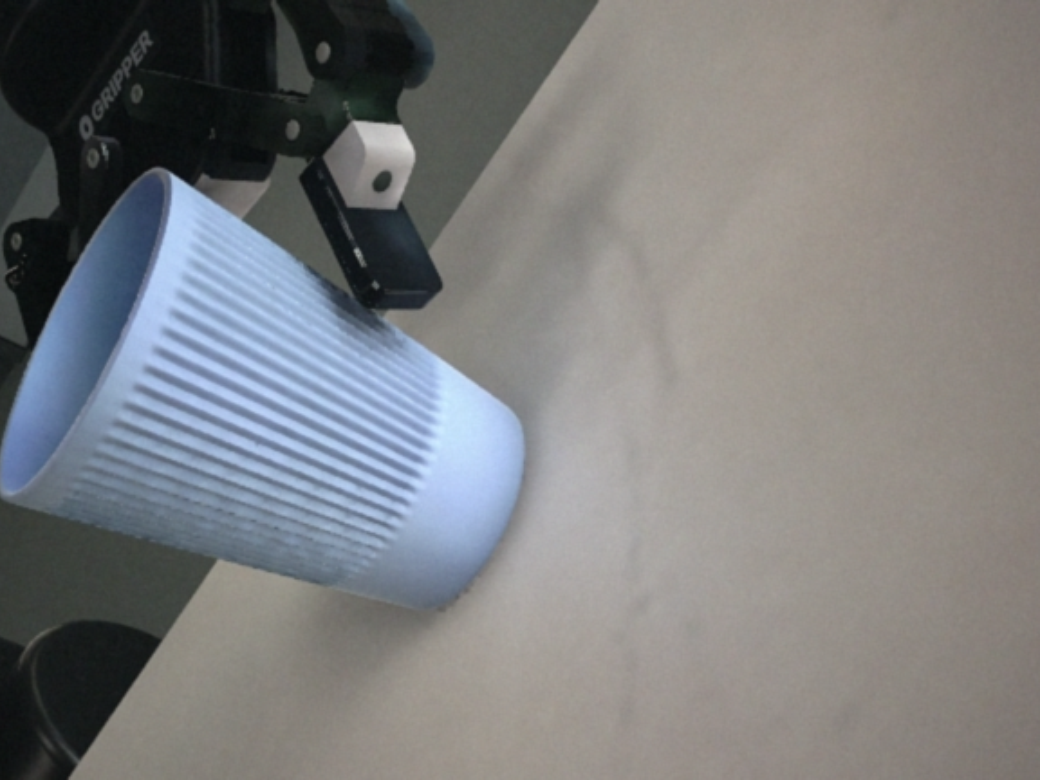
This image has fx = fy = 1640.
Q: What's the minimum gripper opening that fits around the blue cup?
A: About 6.7cm.
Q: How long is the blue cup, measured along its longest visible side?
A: About 12.4cm.
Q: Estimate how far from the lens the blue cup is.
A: About 34.2cm.
